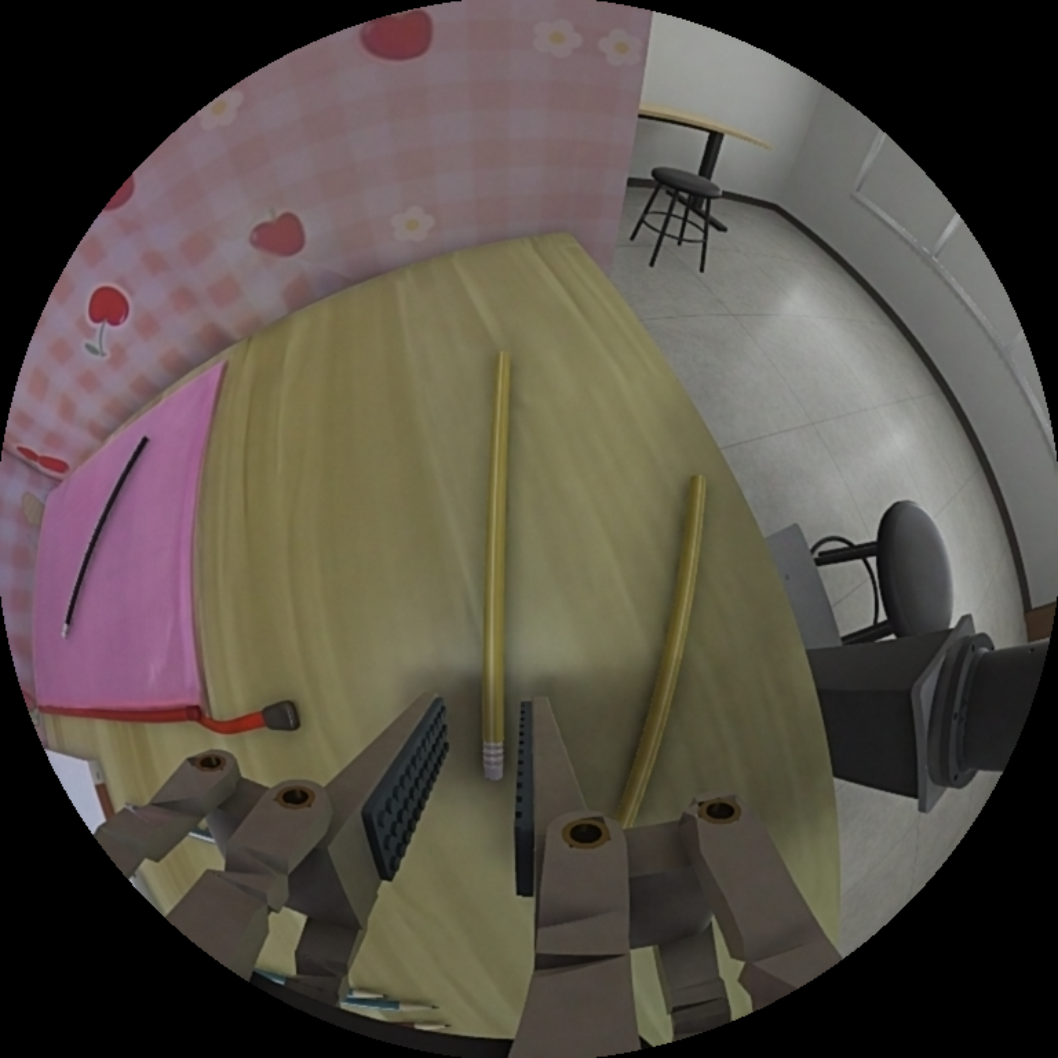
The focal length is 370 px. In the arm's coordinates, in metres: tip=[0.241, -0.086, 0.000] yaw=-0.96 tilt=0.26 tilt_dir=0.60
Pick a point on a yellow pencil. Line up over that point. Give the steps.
Yellow pencil: pixel (491, 642)
Spot straight below the gripper: (492, 714)
Offset right in the image ≈ 0.000 m
Offset up in the image ≈ 0.027 m
Image right, in the arm's axes = (cos(yaw), sin(yaw)) = (cos(-0.96), sin(-0.96)) = (0.574, -0.819)
Image up, in the arm's axes = (-sin(yaw), cos(yaw)) = (0.819, 0.574)
Move = offset right · image right + offset up · image up = 0.000 · (0.574, -0.819) + 0.027 · (0.819, 0.574) = (0.022, 0.015) m
New position = tip + move = (0.241, -0.086) + (0.022, 0.015) = (0.263, -0.071) m
Distance to move = √(0.022² + 0.015²) = 0.027 m
Lined up already (within 0.02 m)? 0.027 ≥ 0.02, so no
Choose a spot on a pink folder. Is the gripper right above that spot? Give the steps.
Pink folder: pixel (142, 562)
Spot straight below the gripper: (492, 714)
Offset right in the image ≈ -0.226 m
Offset up in the image ≈ 0.049 m
Image right, in the arm's axes = (cos(yaw), sin(yaw)) = (cos(-0.96), sin(-0.96)) = (0.574, -0.819)
Image up, in the arm's axes = (-sin(yaw), cos(yaw)) = (0.819, 0.574)
Move = offset right · image right + offset up · image up = -0.226 · (0.574, -0.819) + 0.049 · (0.819, 0.574) = (-0.090, 0.213) m
New position = tip + move = (0.241, -0.086) + (-0.090, 0.213) = (0.151, 0.127) m
Distance to move = √((-0.090)² + 0.213²) = 0.231 m
Lined up (within 0.02 m)? 0.231 ≥ 0.02, so no
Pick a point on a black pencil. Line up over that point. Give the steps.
Black pencil: pixel (120, 482)
Spot straight below the gripper: (492, 714)
Offset right in the image ≈ -0.292 m
Offset up in the image ≈ 0.106 m
Image right, in the arm's axes = (cos(yaw), sin(yaw)) = (cos(-0.96), sin(-0.96)) = (0.574, -0.819)
Image up, in the arm's axes = (-sin(yaw), cos(yaw)) = (0.819, 0.574)
Move = offset right · image right + offset up · image up = -0.292 · (0.574, -0.819) + 0.106 · (0.819, 0.574) = (-0.081, 0.300) m
New position = tip + move = (0.241, -0.086) + (-0.081, 0.300) = (0.160, 0.214) m
Distance to move = √((-0.081)² + 0.300²) = 0.311 m
Lined up already (within 0.02 m)? 0.311 ≥ 0.02, so no
